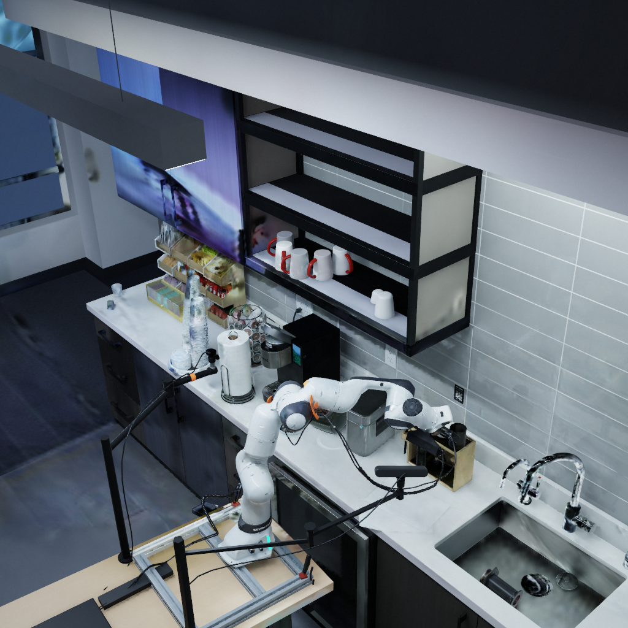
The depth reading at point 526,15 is 1.8 m.
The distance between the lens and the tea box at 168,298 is 4.6 m.
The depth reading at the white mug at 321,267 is 3.5 m.
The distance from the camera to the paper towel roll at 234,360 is 3.7 m.
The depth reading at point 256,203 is 3.5 m.
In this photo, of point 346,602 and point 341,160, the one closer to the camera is point 341,160.
